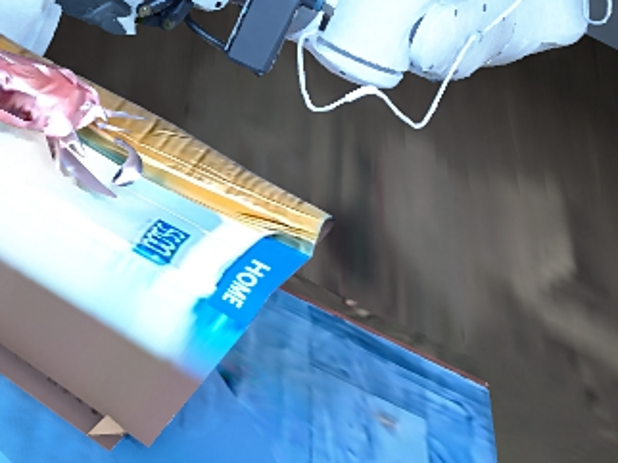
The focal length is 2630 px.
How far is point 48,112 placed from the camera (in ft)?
5.96

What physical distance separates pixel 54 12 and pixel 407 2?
52.6 cm

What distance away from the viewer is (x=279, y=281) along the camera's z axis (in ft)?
5.94

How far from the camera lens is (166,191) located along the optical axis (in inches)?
73.77

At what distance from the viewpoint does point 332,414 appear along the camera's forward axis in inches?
78.97

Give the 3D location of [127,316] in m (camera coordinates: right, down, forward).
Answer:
(-0.123, 0.057, 1.779)

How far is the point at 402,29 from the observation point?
186.5 centimetres

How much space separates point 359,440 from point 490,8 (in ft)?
1.12

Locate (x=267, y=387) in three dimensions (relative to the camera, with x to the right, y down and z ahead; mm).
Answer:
(-31, 117, 1989)

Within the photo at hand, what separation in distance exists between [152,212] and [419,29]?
0.23 m

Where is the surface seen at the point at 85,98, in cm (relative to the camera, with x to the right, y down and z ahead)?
(-15.8, -9.3, 184.8)

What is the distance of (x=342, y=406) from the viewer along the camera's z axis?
79.61 inches

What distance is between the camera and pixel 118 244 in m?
1.77

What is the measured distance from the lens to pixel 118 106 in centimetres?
194.8

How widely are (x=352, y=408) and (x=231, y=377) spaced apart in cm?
10.9

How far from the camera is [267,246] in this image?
1.85 meters
